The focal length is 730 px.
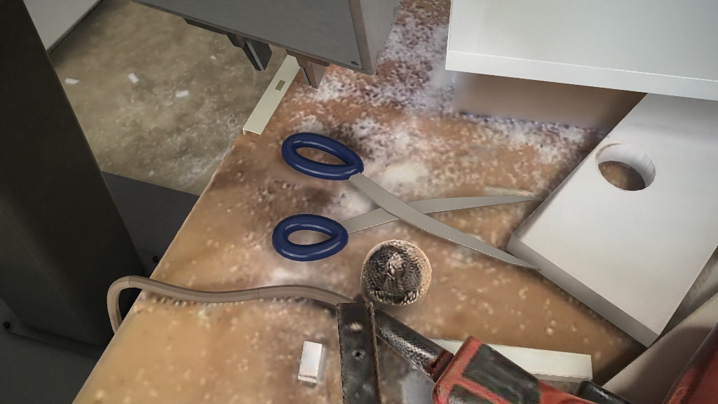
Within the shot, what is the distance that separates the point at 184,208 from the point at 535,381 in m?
1.061

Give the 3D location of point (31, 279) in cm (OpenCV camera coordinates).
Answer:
(-44.8, 10.6, 99.0)

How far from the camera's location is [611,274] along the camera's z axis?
0.408 m

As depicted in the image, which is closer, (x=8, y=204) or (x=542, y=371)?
(x=542, y=371)

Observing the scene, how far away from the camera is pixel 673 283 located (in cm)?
40.5

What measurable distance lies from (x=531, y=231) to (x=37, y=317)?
0.937m

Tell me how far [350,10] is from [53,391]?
1.007 m

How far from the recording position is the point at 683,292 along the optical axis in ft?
1.321

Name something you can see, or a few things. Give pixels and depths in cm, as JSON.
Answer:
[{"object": "black metal bar", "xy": [362, 378], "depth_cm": 33.8}, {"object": "small white block", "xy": [310, 374], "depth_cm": 38.4}, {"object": "round textured knob", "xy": [401, 281], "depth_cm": 39.5}, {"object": "off-white trim strip", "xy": [259, 119], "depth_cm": 47.5}, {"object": "blue handled scissors", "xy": [393, 212], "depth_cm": 43.8}]

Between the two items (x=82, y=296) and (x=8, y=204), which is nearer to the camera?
(x=8, y=204)

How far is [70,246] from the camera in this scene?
3.178 ft

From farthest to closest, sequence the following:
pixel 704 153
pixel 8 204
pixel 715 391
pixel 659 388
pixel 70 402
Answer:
pixel 70 402 > pixel 8 204 > pixel 704 153 > pixel 659 388 > pixel 715 391

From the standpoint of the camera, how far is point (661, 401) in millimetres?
373

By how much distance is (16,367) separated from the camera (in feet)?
3.774

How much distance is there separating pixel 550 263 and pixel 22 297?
89.5 cm

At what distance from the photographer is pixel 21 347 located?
116.8 cm

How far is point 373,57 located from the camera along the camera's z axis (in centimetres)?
37.8

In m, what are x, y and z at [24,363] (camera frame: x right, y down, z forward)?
(-0.533, 0.257, 1.154)
